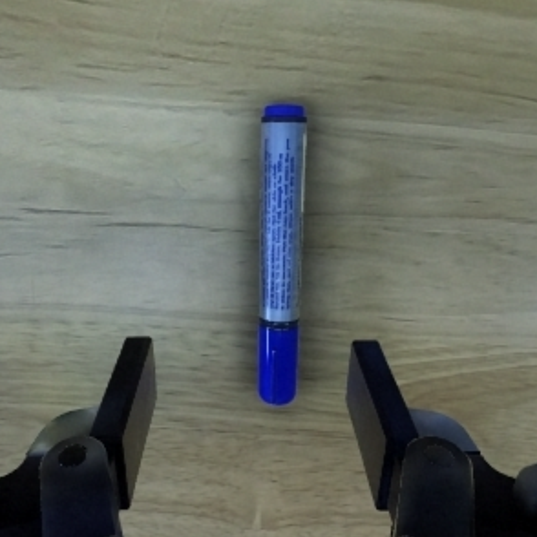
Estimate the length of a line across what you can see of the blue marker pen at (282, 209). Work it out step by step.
Real span ~ 9.2 cm
Edges: (280, 330), (284, 104)
Apparent span = sqrt((284 - 280)**2 + (330 - 104)**2) = 226 px
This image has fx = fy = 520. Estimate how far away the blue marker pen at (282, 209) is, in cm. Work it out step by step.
Depth = focal length * real span / apparent span = 520 * 9.2 / 226 = 21.2 cm
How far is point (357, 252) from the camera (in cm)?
23.0
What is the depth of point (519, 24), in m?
0.21
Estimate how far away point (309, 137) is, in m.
0.22
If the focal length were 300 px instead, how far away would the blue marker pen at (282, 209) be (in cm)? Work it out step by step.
Depth = focal length * real span / apparent span = 300 * 9.2 / 226 = 12.2 cm
